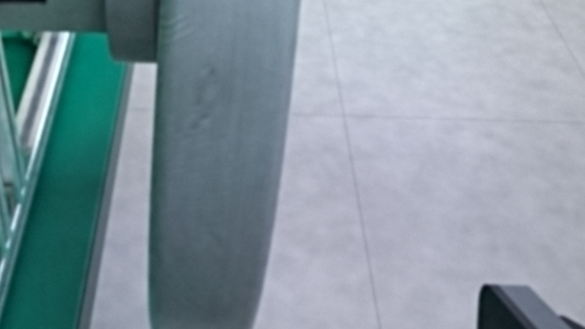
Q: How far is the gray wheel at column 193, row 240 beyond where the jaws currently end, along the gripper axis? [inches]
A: 2.9
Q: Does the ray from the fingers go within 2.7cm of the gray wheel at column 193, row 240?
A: Yes
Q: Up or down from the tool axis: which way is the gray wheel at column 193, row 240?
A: down
